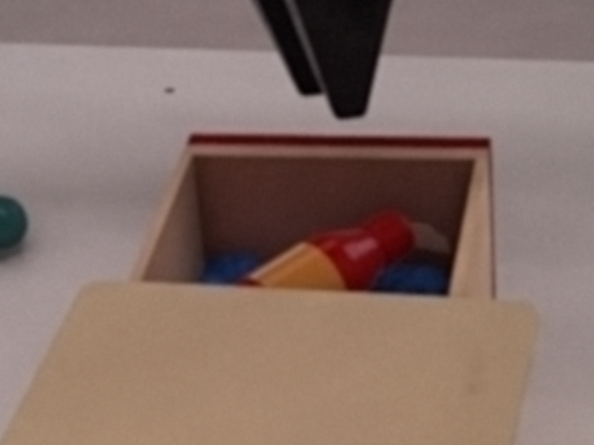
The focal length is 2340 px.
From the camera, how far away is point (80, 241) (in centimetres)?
96.9

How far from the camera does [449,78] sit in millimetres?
1074

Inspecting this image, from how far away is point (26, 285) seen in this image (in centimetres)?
94.2

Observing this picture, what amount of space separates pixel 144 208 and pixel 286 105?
0.347 feet

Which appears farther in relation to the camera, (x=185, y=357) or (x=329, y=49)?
(x=329, y=49)

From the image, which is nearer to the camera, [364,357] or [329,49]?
[364,357]

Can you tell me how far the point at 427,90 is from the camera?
1065 mm

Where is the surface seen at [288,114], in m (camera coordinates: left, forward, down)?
(0.004, 1.055, -0.049)

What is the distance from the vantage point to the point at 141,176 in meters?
1.014

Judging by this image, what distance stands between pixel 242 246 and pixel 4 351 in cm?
11.7

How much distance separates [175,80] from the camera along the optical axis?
3.584 feet

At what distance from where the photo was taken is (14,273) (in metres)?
0.950

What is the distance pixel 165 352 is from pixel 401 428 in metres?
0.084

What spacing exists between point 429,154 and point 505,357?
5.60 inches

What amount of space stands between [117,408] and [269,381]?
0.046 metres

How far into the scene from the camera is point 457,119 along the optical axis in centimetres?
103.9

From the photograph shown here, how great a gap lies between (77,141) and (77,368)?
35.8 centimetres

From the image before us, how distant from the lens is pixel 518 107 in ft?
3.428

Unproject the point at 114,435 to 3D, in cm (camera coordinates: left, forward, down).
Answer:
(5.2, 66.8, 6.1)

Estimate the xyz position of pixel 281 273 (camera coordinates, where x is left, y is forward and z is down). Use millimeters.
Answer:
(5, 769, 17)
